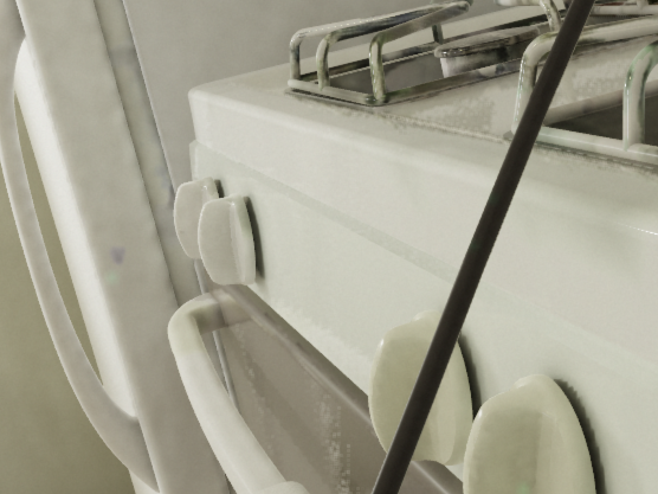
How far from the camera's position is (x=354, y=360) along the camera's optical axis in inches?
23.04

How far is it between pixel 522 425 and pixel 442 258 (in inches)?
4.56

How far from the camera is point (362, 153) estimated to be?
0.53m

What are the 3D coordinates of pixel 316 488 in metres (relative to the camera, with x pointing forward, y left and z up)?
(0.763, 0.007, -0.137)

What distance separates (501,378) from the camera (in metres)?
0.41

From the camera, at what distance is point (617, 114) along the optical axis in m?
0.53

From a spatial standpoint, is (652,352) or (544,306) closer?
(652,352)

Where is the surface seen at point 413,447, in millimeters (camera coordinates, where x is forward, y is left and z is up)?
(241, -15, -36)

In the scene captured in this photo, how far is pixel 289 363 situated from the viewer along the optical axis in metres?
0.73

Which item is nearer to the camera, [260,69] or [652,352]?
[652,352]

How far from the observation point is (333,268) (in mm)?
596

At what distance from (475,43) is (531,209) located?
0.44 m

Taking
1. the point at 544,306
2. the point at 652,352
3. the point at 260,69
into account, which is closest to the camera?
the point at 652,352

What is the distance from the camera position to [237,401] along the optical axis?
1039 millimetres

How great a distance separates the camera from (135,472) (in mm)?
1054

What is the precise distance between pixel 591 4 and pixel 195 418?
0.79 meters

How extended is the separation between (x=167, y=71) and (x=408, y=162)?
21.30 inches

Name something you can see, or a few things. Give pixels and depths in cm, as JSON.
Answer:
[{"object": "stove knob", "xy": [544, 492], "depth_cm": 35.5}]
